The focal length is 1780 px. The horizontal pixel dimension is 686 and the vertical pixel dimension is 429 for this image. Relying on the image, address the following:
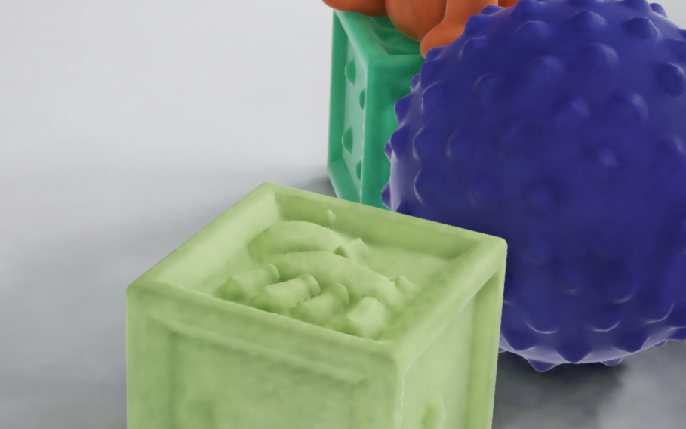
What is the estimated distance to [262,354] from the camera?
1.038 ft

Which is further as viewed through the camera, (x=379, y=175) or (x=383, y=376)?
(x=379, y=175)

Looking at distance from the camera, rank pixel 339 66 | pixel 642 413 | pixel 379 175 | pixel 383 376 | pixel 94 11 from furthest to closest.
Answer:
pixel 94 11 → pixel 339 66 → pixel 379 175 → pixel 642 413 → pixel 383 376

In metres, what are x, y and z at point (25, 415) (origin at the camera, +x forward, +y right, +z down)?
(0.382, -0.068, 0.043)

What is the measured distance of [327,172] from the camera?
0.497 m

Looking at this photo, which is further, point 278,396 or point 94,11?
point 94,11

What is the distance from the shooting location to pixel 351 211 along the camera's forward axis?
1.160ft

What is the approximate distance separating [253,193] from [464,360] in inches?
2.14

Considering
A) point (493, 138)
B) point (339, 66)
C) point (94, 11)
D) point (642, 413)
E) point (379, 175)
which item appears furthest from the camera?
point (94, 11)

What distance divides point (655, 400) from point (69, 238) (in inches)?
6.20

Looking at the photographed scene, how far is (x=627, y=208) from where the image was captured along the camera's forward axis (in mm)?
361

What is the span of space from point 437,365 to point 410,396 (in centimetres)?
1.2

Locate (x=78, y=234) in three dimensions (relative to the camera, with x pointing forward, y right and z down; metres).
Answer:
(0.462, -0.069, 0.005)

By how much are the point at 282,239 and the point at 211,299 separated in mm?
29

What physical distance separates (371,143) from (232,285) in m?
0.121

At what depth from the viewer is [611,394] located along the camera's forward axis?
0.399m

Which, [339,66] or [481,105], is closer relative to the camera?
[481,105]

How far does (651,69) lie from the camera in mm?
368

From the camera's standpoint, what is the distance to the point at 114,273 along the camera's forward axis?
0.443 m

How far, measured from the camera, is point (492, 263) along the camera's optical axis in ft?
1.110

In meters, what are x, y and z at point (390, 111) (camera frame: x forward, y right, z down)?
(0.438, 0.012, -0.025)

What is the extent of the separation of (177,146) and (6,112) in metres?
0.058

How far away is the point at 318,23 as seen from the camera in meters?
0.617
